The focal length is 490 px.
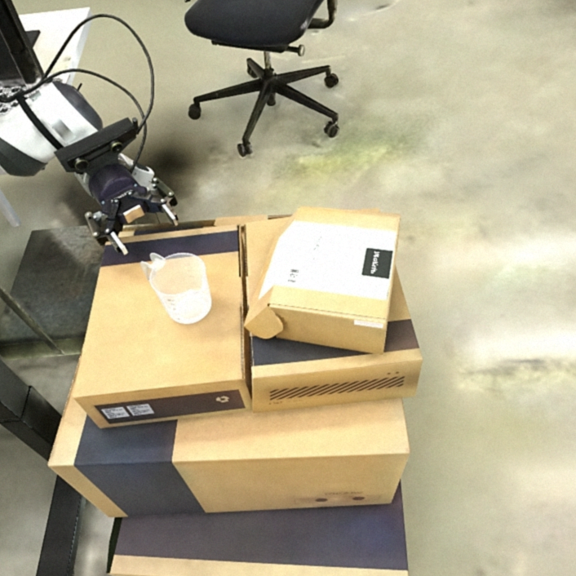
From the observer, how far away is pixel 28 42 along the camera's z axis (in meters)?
1.086

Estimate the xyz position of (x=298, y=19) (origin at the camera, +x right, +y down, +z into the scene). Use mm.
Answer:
(37, -976, 1771)

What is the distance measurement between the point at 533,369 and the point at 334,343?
1.013 metres

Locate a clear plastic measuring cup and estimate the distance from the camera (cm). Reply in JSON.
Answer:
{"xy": [189, 286], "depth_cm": 78.3}

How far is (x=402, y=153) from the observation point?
2.098 meters

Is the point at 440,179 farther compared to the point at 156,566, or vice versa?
the point at 440,179

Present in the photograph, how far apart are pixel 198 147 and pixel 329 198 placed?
0.682 metres

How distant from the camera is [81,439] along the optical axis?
76.4 centimetres

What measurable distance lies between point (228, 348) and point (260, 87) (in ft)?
5.917

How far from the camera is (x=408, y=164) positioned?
2053mm

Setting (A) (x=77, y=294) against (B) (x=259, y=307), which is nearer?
(B) (x=259, y=307)

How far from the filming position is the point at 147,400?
71.2cm

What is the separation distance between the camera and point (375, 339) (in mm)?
666

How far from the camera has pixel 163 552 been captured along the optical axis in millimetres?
902

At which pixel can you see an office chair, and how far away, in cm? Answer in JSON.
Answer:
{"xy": [230, 18], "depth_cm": 183.3}

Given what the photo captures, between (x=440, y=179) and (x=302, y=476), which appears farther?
(x=440, y=179)

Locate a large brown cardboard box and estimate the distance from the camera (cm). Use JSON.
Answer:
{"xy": [116, 475], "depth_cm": 77.3}

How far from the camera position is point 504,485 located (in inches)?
49.67

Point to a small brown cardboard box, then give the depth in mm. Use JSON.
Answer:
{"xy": [341, 254], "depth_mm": 705}

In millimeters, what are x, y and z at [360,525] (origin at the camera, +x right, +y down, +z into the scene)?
(132, 436, 908)

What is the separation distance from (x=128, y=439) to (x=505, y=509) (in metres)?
0.964
